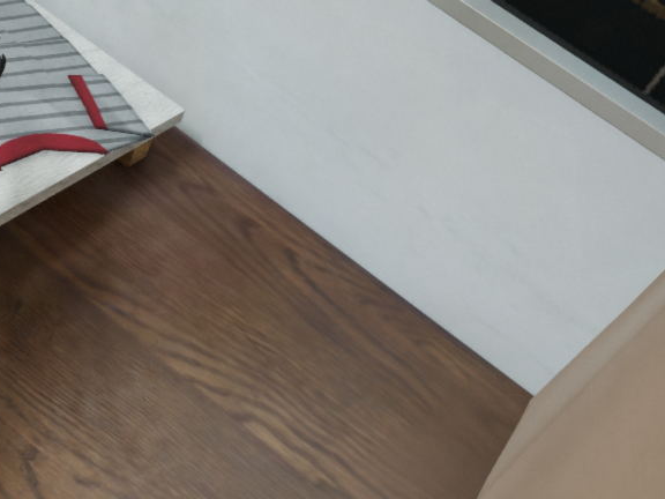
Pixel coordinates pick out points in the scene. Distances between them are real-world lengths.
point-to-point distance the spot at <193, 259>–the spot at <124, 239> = 9 centimetres.
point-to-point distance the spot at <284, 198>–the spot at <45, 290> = 39 centimetres.
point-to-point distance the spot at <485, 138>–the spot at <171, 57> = 46 centimetres.
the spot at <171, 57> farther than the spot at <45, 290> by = 27 centimetres.
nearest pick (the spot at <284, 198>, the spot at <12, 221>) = The spot at <12, 221>.
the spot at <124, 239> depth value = 109 centimetres.
